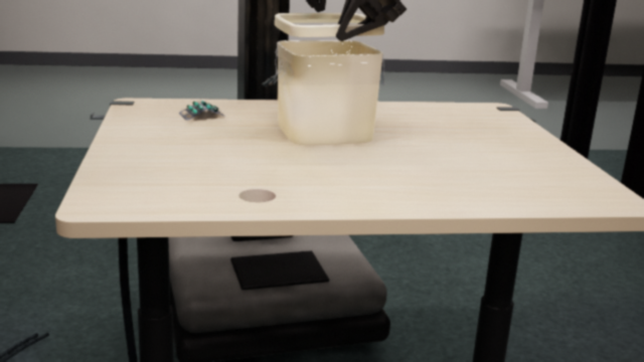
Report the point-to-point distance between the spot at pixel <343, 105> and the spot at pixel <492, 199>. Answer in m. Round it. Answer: 0.3 meters
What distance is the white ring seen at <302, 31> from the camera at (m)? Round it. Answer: 1.2 meters
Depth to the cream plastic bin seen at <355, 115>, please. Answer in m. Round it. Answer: 1.2 meters
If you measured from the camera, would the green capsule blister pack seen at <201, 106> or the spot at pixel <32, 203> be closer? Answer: The green capsule blister pack seen at <201, 106>
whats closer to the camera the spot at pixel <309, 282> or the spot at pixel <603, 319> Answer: The spot at pixel <309, 282>
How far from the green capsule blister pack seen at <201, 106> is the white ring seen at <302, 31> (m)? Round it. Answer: 0.3 meters
